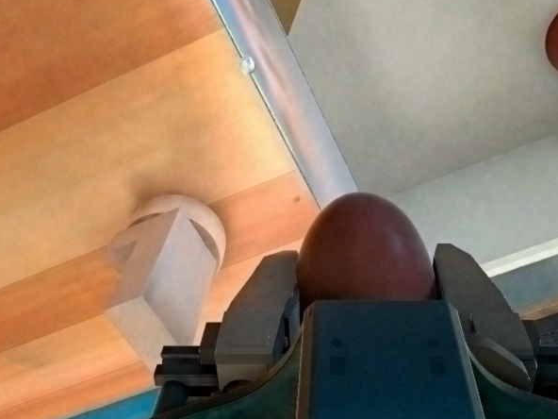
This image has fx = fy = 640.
lateral correction for the light wooden ring at [192, 207]	left
axial distance tip to the light wooden ring at [192, 207]	6.5 cm
